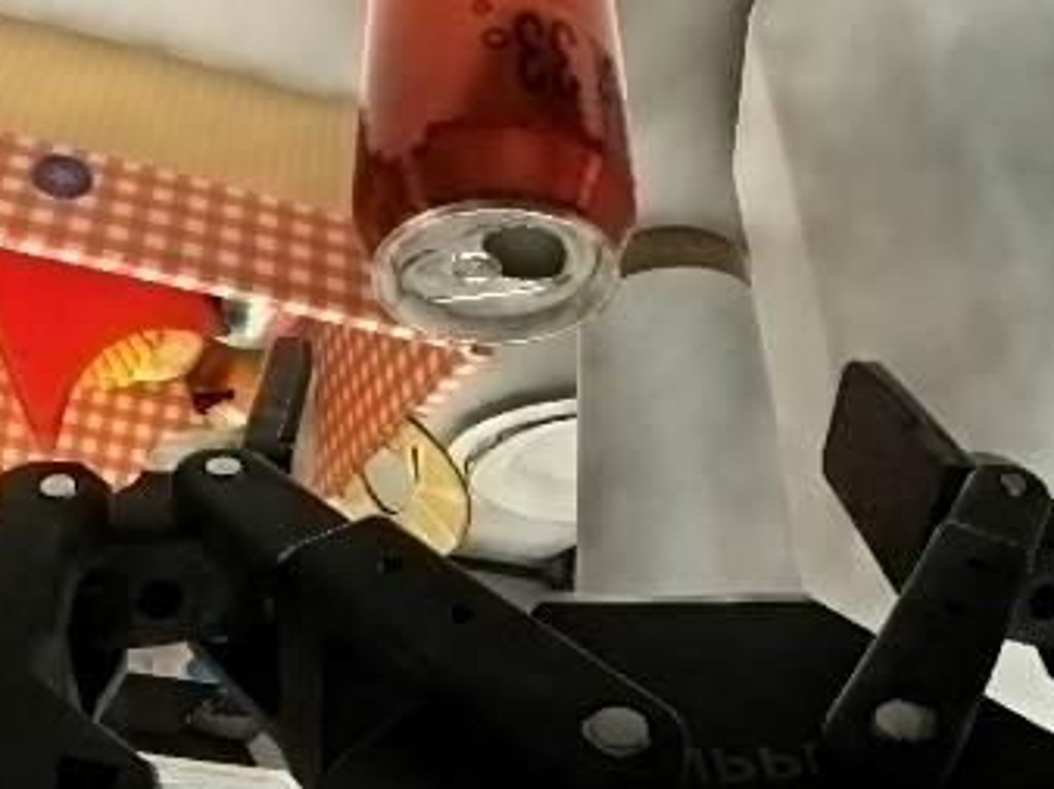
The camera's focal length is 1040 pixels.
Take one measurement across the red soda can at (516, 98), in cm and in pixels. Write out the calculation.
Actual size ≈ 6.1 cm
Edge pixels: (358, 98), (626, 98)
Size in pixels = 626 − 358 = 268 px
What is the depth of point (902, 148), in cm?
22.5
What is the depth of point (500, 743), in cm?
7.6
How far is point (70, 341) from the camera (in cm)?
33.8
